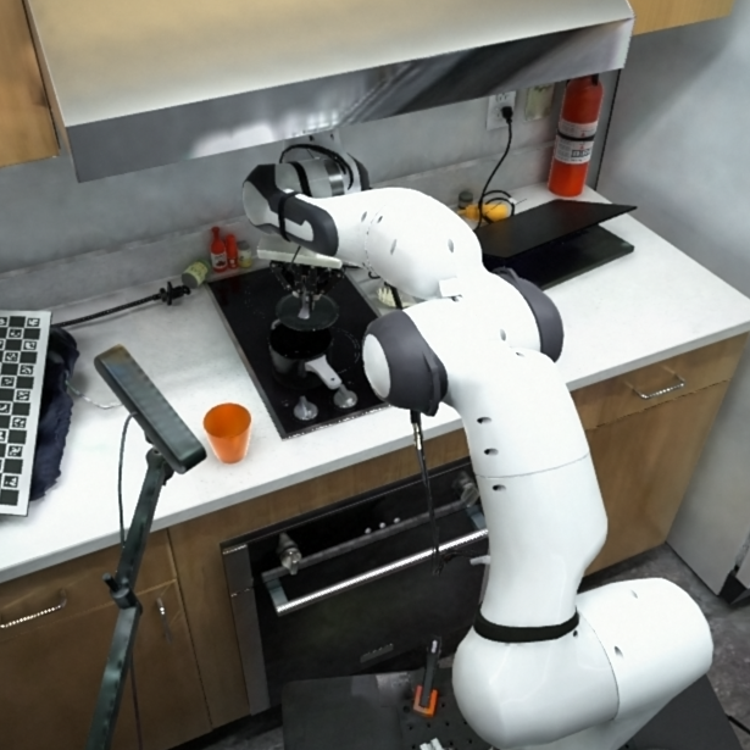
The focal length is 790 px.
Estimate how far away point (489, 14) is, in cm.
101.4
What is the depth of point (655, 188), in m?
1.829
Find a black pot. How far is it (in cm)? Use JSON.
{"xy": [305, 368], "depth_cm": 138.3}
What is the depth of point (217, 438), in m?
1.242
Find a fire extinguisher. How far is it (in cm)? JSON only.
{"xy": [589, 92], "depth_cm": 174.4}
